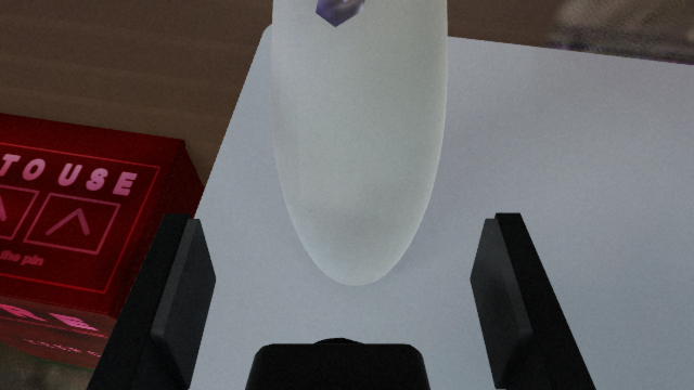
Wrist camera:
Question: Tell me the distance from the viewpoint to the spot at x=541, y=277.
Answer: 11.9 centimeters

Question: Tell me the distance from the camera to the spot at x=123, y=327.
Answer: 10.9 centimeters

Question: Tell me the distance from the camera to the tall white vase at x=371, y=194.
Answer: 19.3 centimeters

